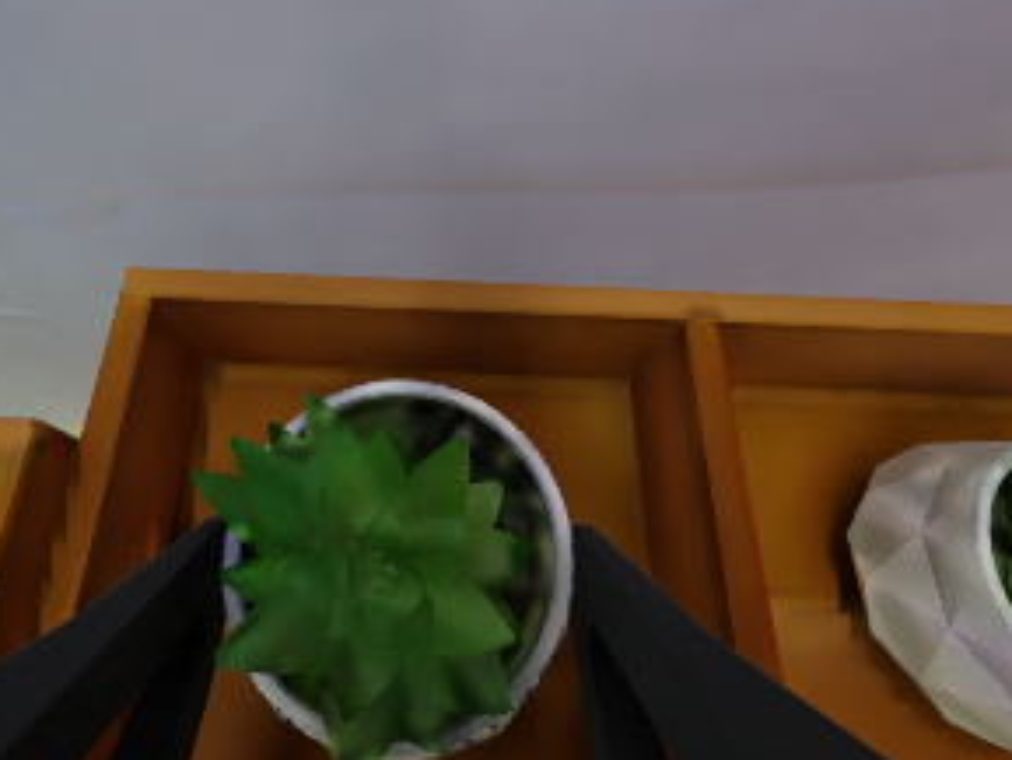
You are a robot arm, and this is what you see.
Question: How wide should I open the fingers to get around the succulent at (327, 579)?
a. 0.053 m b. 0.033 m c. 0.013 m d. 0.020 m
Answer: a

